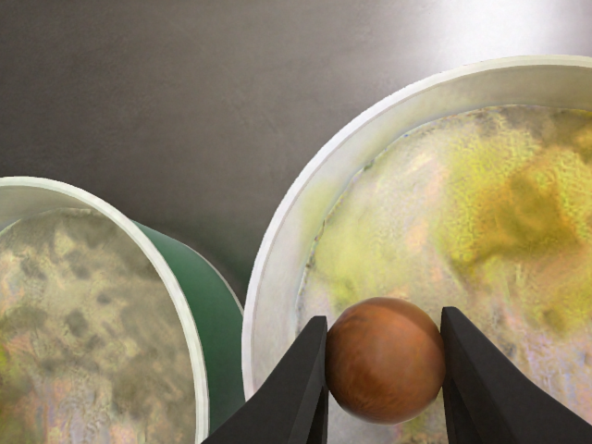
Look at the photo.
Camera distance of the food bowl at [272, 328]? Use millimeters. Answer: About 161 millimeters from the camera.
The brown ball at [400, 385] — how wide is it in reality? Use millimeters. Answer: Around 24 millimeters, I'd say.
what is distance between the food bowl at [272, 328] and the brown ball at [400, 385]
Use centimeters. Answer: The distance is about 7.4 centimeters.
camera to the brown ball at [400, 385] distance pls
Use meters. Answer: I'd estimate 0.096 meters.
